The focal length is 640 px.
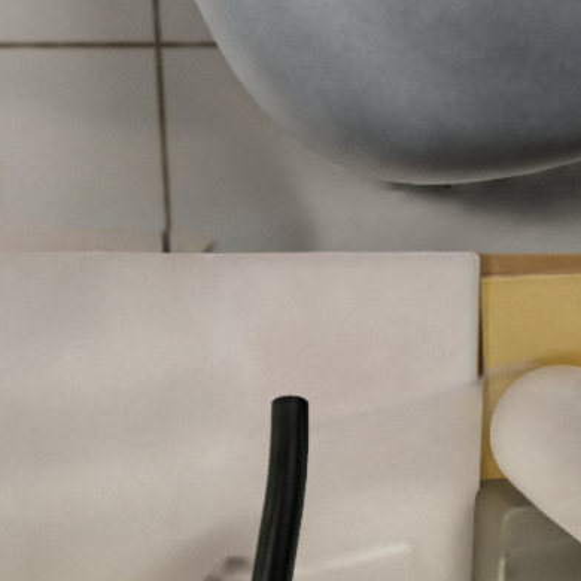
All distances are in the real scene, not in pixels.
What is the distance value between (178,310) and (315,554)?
5.63 inches

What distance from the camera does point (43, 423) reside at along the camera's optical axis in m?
0.30

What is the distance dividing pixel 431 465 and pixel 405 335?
69mm

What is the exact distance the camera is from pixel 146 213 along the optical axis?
59.7cm

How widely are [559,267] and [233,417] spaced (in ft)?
0.61

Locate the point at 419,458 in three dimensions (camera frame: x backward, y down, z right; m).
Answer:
(-0.324, 0.086, 0.066)

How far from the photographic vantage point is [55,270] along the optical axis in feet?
0.98

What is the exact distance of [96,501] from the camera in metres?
0.31

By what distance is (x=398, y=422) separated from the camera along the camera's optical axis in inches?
12.65

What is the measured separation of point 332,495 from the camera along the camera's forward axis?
0.32 meters

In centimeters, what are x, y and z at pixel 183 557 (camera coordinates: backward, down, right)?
(-31.4, 13.5, -5.4)

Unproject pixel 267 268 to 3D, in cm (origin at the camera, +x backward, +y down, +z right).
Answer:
(-31.0, -0.9, -1.1)

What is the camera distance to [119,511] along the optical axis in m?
0.31

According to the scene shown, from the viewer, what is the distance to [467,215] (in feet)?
2.06

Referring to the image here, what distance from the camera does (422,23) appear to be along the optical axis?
35.9cm

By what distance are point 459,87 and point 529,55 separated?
0.04 metres
